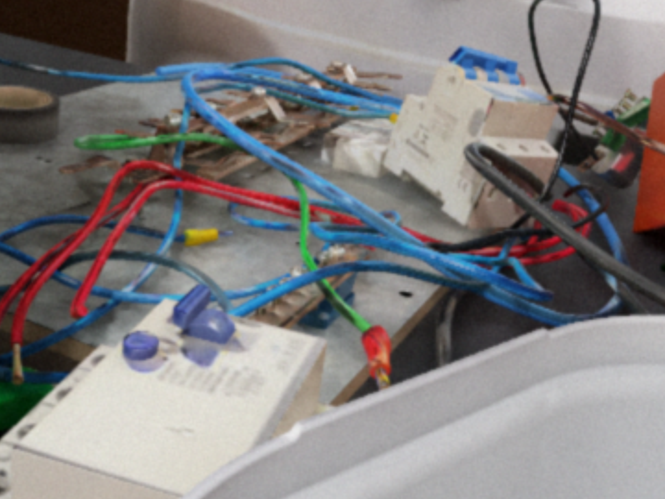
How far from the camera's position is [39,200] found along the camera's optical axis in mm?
452

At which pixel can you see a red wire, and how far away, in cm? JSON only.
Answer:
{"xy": [126, 219], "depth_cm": 37.5}

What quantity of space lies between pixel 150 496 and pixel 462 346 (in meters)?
0.235

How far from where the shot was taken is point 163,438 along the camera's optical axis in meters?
0.195

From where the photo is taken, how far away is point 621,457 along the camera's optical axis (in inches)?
7.79

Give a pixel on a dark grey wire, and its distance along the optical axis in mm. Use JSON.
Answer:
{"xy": [568, 233], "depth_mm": 365}

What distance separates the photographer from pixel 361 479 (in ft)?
0.484

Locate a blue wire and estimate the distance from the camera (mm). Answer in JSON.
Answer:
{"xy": [462, 263], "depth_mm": 271}

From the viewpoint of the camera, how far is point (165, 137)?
447mm

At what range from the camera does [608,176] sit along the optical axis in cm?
60.2

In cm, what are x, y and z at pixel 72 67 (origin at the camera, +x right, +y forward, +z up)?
(-20.6, 72.3, 14.4)

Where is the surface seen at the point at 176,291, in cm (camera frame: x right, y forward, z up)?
(-6.6, 38.6, -1.8)

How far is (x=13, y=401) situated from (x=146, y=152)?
264mm

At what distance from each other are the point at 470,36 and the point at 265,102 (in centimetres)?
23.1

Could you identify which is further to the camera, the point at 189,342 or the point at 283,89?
the point at 283,89

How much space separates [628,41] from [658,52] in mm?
26

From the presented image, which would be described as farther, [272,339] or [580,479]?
[272,339]

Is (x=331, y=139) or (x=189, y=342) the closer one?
(x=189, y=342)

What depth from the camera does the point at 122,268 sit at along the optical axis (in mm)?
397

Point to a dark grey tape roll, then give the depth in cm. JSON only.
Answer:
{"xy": [34, 111], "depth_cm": 51.4}

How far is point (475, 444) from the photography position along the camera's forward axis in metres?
0.166
